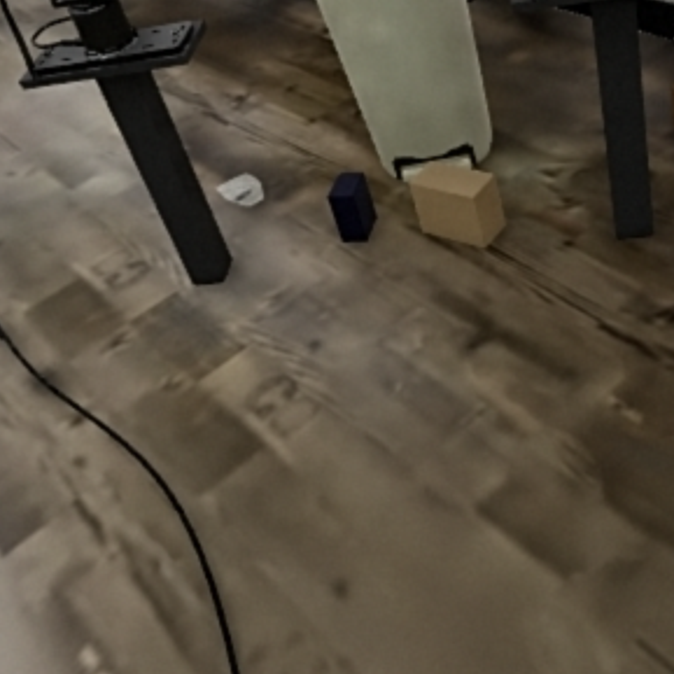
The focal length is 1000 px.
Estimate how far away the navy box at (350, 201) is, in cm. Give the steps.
Physical size ≈ 10.6 cm
Edge pixels: (342, 172), (362, 242)
Apparent size = √((362 − 342)² + (242 − 172)²) = 73 px
Distance from the camera = focal length × physical size ÷ apparent size = 1000 × 10.6 ÷ 73 = 145.2 cm
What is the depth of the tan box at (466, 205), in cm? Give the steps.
Physical size ≈ 13.1 cm
Edge pixels: (412, 194), (503, 214)
Apparent size = √((503 − 412)² + (214 − 194)²) = 93 px
Distance from the camera = focal length × physical size ÷ apparent size = 1000 × 13.1 ÷ 93 = 140.9 cm
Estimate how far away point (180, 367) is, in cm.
134.5
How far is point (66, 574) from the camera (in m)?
1.12
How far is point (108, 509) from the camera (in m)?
1.18
